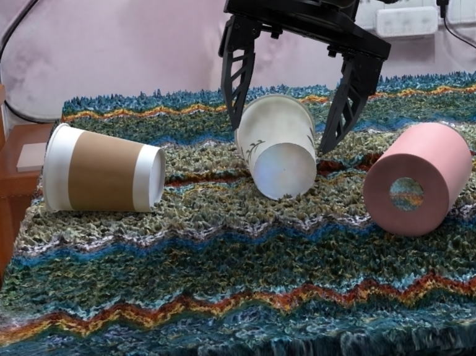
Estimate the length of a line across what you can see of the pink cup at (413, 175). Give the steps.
Actual size ≈ 6.5 cm
Edge pixels: (382, 154), (454, 202)
Size in pixels = √((454 - 382)² + (202 - 154)²) = 87 px
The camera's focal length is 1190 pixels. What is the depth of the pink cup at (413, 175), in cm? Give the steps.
Depth = focal length × actual size / size in pixels = 1190 × 6.5 / 87 = 88.9 cm
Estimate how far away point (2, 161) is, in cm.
233.4
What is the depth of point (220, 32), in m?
2.613
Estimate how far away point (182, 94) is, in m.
1.380
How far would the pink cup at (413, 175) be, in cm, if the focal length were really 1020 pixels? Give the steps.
Depth = focal length × actual size / size in pixels = 1020 × 6.5 / 87 = 76.2 cm
